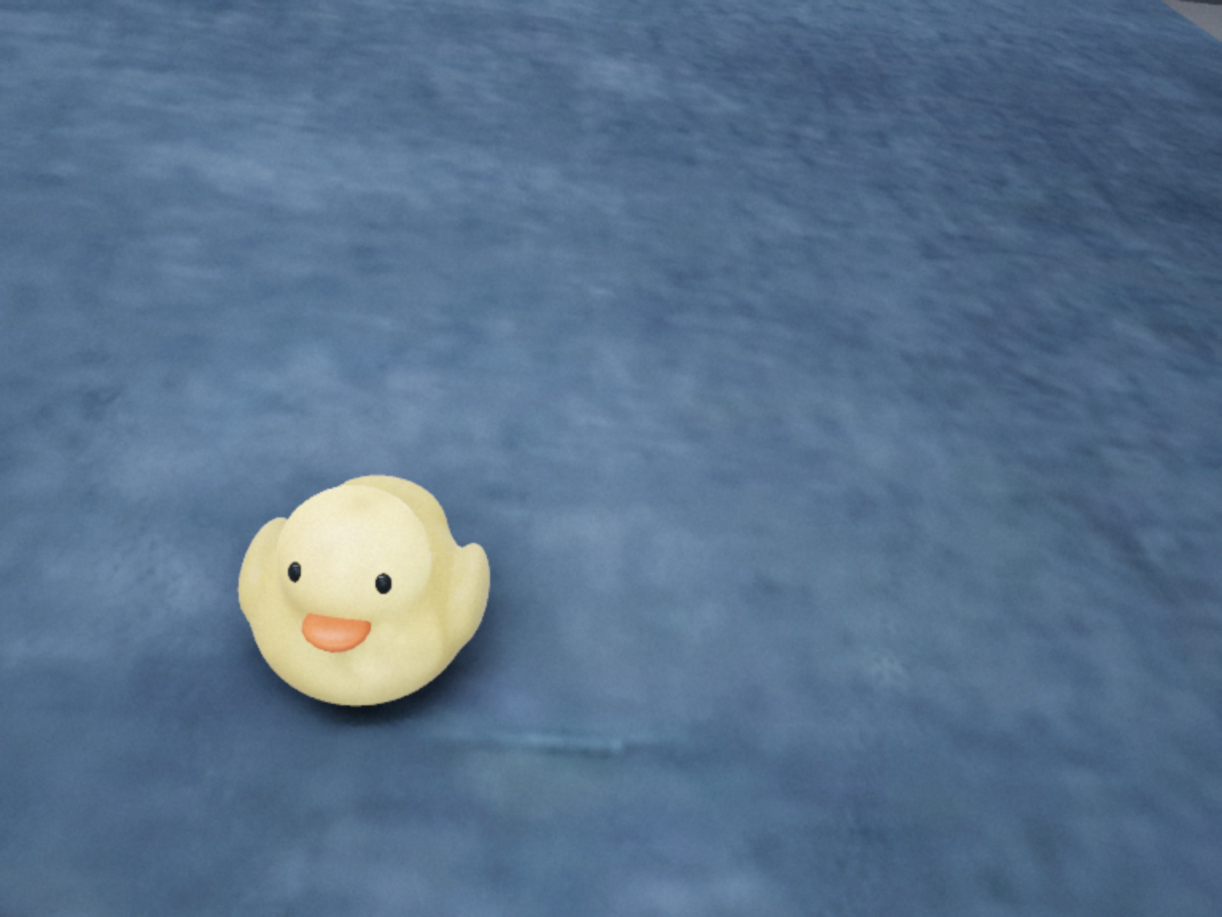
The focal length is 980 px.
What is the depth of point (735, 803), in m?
0.151
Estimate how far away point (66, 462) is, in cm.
18.6
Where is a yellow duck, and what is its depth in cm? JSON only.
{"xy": [379, 565], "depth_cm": 13.5}
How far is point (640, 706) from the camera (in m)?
0.162
